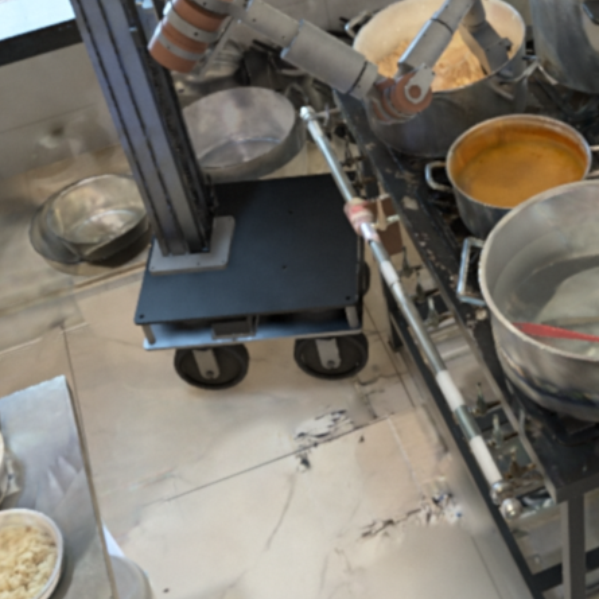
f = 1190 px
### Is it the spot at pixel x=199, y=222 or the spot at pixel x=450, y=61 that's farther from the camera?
the spot at pixel x=199, y=222

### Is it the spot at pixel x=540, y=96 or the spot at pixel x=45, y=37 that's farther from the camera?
the spot at pixel x=45, y=37

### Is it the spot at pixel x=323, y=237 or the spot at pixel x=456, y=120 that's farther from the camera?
the spot at pixel x=323, y=237

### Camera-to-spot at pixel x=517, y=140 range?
approximately 2.21 m

